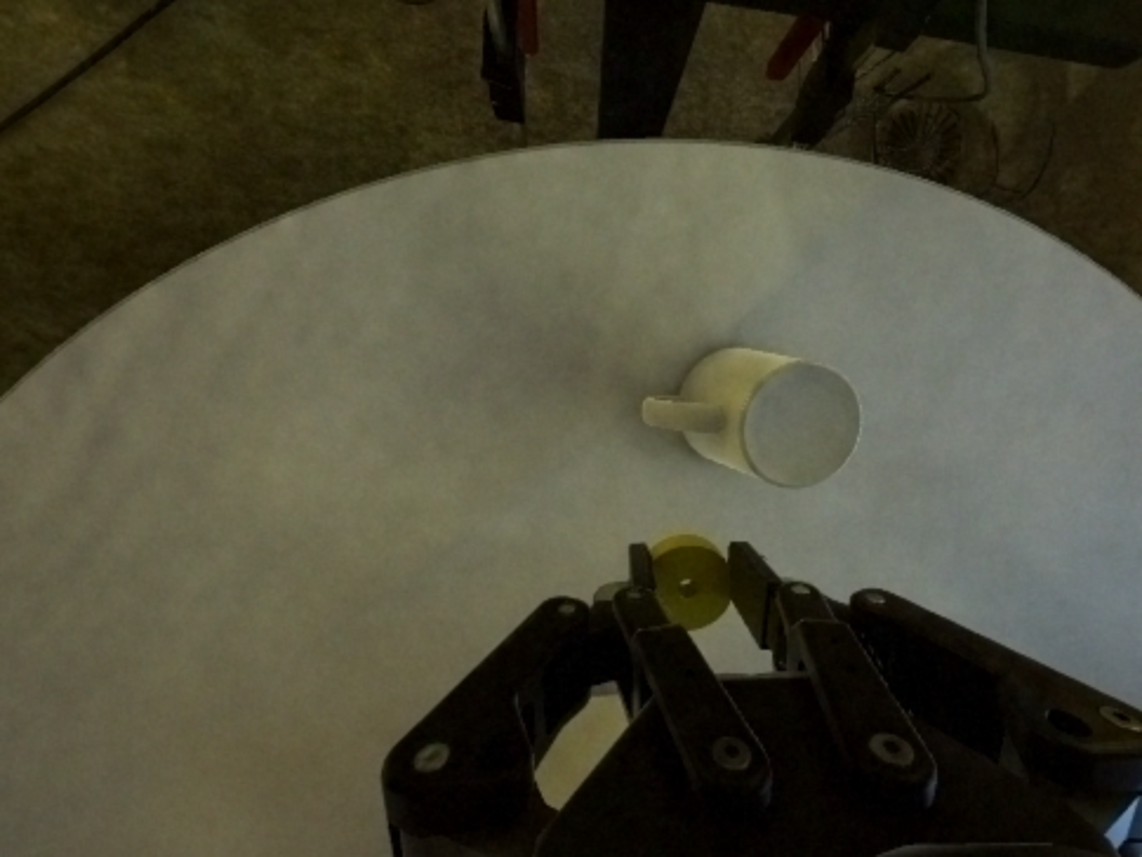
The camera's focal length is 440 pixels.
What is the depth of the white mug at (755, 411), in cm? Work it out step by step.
Actual size ≈ 6.4 cm
Edge pixels: (732, 468), (778, 355)
Size in the image = √((778 - 732)² + (468 - 355)²) = 122 px
Depth = focal length × actual size / size in the image = 440 × 6.4 / 122 = 23.1 cm
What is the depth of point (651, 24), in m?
0.38
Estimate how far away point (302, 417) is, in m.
0.29
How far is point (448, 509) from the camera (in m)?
0.32
